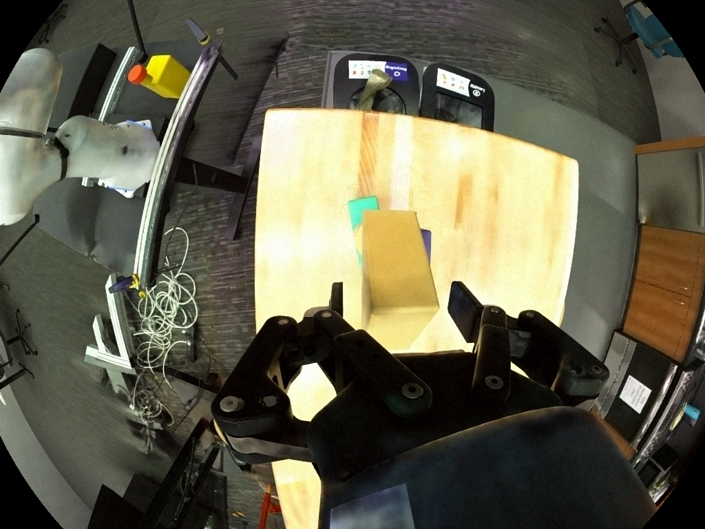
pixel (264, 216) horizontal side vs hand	left
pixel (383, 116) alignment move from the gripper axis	0.023 m to the right, then 0.161 m up
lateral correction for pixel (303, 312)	left
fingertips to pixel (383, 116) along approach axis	0.278 m
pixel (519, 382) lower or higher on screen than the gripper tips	lower
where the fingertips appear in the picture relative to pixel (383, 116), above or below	below
